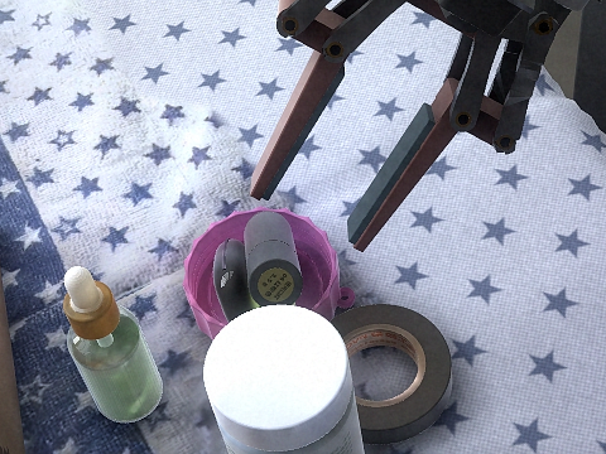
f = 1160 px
Say the depth of pixel (513, 90). Answer in a sentence.
Its depth is about 42.3 centimeters.
Work out how far pixel (239, 223) is from the camera's viewpoint. Tell me briefly.
53.7 centimeters, roughly.
What's the depth to the dark tape roll @ (385, 420)? Tell me briefly.
Roughly 47.0 centimeters from the viewpoint.
I want to know how far pixel (253, 295) is from the camera. Tell me briefly.
46.6 centimeters from the camera.
Which of these two is further from the camera: pixel (268, 401), the dark grey lipstick tube @ (270, 264)? Tell me briefly.
The dark grey lipstick tube @ (270, 264), by depth.
Verify: pixel (581, 29) has smaller depth from the camera than pixel (279, 294). Write 1 for yes and 0 for no.
0
